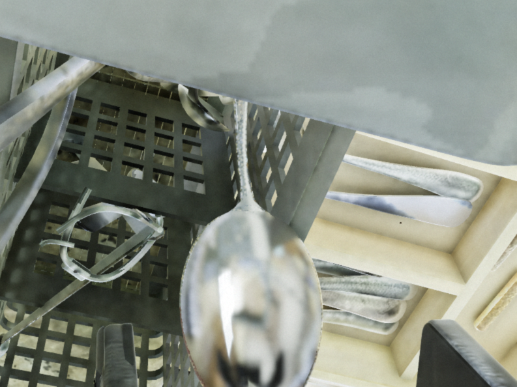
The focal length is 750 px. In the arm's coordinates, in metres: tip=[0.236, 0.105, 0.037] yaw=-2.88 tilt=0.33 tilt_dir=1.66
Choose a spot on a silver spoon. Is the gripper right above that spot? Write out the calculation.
Silver spoon: pixel (274, 279)
Where the gripper would land: (252, 206)
Offset right in the image ~ 0.004 m
Offset up in the image ~ -0.007 m
Image right, in the arm's axes = (cos(yaw), sin(yaw)) = (cos(-2.88), sin(-2.88)) = (-0.966, -0.259)
Image up, in the arm's axes = (-sin(yaw), cos(yaw)) = (0.259, -0.966)
Move = offset right * image right + offset up * image up = 0.004 * (-0.966, -0.259) + (-0.007) * (0.259, -0.966) = (-0.006, 0.006) m
New position = tip + move = (0.236, 0.105) + (-0.006, 0.006) = (0.230, 0.111) m
Length of the move = sqrt((-0.006)**2 + 0.006**2) = 0.008 m
Lined up (within 0.02 m)? 0.008 < 0.02, so yes
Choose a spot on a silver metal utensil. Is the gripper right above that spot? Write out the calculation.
Silver metal utensil: pixel (102, 216)
Where the gripper would land: (252, 206)
Offset right in the image ~ -0.049 m
Offset up in the image ~ -0.045 m
Image right, in the arm's axes = (cos(yaw), sin(yaw)) = (cos(-2.88), sin(-2.88)) = (-0.966, -0.259)
Image up, in the arm's axes = (-sin(yaw), cos(yaw)) = (0.259, -0.966)
Move = offset right * image right + offset up * image up = -0.049 * (-0.966, -0.259) + (-0.045) * (0.259, -0.966) = (0.036, 0.056) m
New position = tip + move = (0.236, 0.105) + (0.036, 0.056) = (0.272, 0.161) m
Length of the move = sqrt(0.036**2 + 0.056**2) = 0.067 m
Lined up (within 0.02 m)? 0.067 >= 0.02, so no
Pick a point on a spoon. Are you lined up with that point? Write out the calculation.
Spoon: pixel (201, 117)
Where the gripper would land: (252, 206)
Offset right in the image ~ -0.012 m
Offset up in the image ~ -0.018 m, after correcting for the viewing angle (in raw pixels, the point is above the landing spot)
Image right, in the arm's axes = (cos(yaw), sin(yaw)) = (cos(-2.88), sin(-2.88)) = (-0.966, -0.259)
Image up, in the arm's axes = (-sin(yaw), cos(yaw)) = (0.259, -0.966)
Move = offset right * image right + offset up * image up = -0.012 * (-0.966, -0.259) + (-0.018) * (0.259, -0.966) = (0.007, 0.020) m
New position = tip + move = (0.236, 0.105) + (0.007, 0.020) = (0.243, 0.125) m
Length of the move = sqrt(0.007**2 + 0.020**2) = 0.021 m
Lined up (within 0.02 m)? 0.021 >= 0.02, so no
